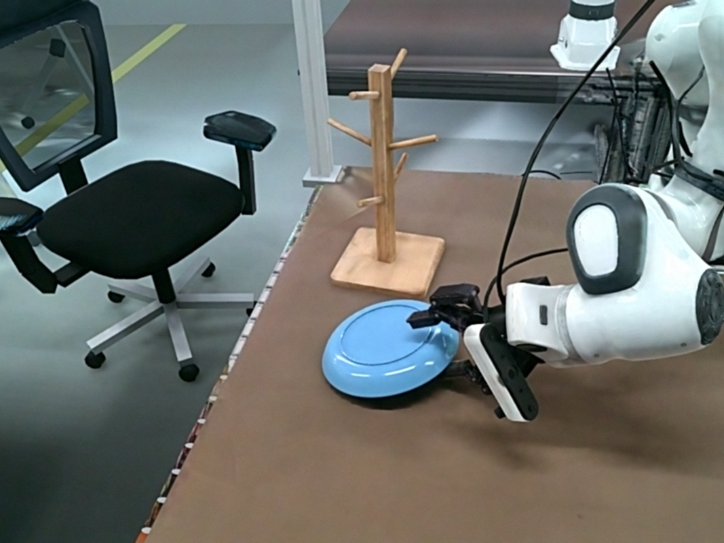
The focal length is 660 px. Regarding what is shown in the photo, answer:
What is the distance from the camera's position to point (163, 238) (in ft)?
5.694

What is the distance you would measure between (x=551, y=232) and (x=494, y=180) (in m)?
0.202

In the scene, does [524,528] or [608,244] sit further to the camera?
[524,528]

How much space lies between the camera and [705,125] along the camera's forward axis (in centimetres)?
69.5

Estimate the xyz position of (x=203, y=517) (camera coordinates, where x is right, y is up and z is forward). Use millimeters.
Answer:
(-183, -283, 757)

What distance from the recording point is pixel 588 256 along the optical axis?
651 mm

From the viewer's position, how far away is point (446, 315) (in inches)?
31.85

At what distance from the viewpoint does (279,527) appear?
29.24 inches

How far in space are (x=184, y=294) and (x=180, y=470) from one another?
1.375 m

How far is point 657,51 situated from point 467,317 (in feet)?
1.534

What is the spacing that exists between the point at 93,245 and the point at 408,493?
1.267 meters

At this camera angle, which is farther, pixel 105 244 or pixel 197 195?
pixel 197 195

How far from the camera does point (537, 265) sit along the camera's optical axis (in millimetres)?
1102

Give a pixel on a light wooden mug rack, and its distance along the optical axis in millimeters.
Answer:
(390, 251), 1089 millimeters

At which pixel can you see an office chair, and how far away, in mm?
(155,216), 1814 mm

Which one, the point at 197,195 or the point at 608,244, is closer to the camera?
the point at 608,244

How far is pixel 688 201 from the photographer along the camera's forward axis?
70.9 cm

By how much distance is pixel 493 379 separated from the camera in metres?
0.702

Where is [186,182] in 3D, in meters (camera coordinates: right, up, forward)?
(-0.522, 0.266, 1.960)
